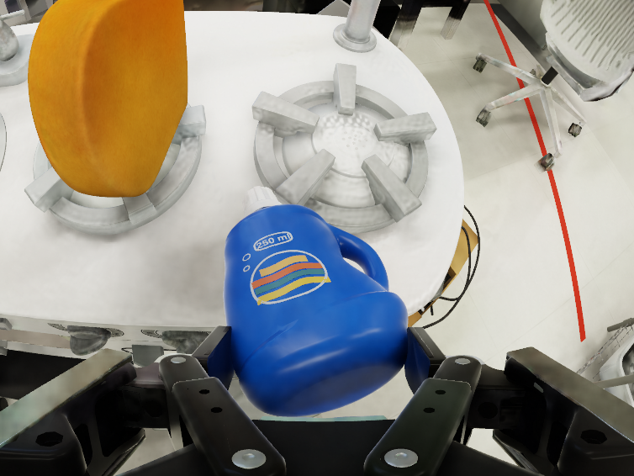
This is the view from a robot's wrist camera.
Let me know whether the blue toy @ (291, 364) exceeds 9.9 centimeters in width.
A) No B) Yes
A

